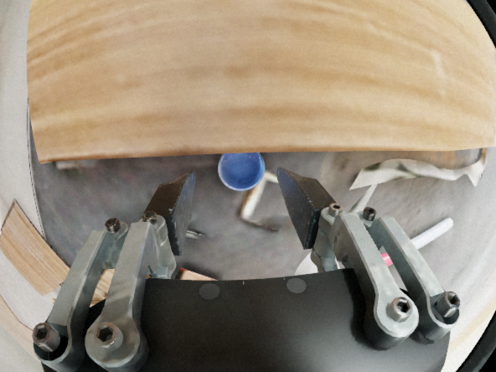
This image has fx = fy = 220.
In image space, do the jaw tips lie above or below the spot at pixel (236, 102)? below
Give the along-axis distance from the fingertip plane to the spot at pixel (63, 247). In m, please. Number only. 0.014
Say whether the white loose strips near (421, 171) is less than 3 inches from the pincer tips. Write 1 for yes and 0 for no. 0
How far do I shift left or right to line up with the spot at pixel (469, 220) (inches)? right: 15.3
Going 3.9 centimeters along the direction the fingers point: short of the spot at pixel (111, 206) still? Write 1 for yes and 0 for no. 0
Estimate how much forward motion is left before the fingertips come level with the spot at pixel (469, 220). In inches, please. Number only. 0.4
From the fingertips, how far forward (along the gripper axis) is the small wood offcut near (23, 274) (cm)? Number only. 0.6
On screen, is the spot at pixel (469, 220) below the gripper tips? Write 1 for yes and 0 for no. 1
